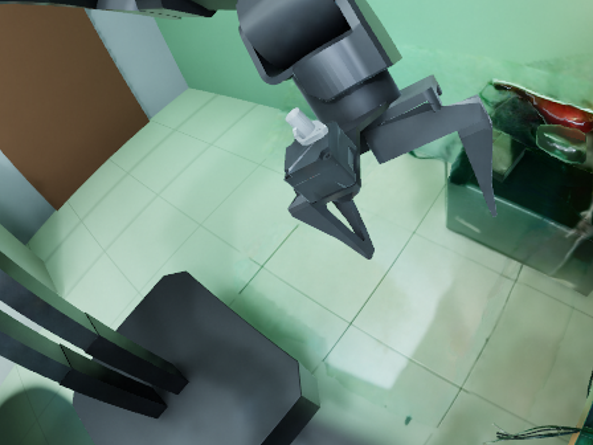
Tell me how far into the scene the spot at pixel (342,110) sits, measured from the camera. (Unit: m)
0.204
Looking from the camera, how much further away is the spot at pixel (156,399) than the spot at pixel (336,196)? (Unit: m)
0.664
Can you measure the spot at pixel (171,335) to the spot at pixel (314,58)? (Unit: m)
0.963
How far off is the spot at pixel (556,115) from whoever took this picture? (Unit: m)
0.788
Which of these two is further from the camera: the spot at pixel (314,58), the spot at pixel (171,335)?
spot at pixel (171,335)
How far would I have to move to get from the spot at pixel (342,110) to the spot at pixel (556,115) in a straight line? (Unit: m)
0.937
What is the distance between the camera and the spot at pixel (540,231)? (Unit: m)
0.867
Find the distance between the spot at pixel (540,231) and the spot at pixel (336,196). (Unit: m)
0.987
